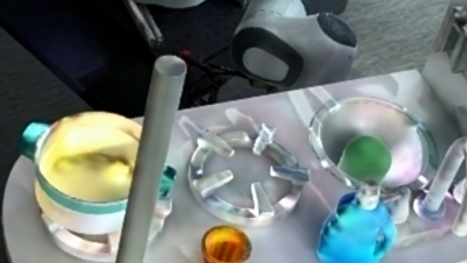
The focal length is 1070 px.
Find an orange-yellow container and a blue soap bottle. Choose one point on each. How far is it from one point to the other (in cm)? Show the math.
Orange-yellow container: pixel (222, 251), depth ≈ 112.8 cm
Blue soap bottle: pixel (361, 245), depth ≈ 114.0 cm
Gap in the image plane ≈ 14.6 cm
Depth gap = 114.0 - 112.8 = 1.2 cm
Total distance = sqrt(gap in the image plane^2 + depth gap^2) = sqrt(14.6^2 + 1.2^2) = 14.6 cm
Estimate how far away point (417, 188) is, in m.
1.296
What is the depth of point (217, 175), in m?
1.201
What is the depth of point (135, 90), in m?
1.873
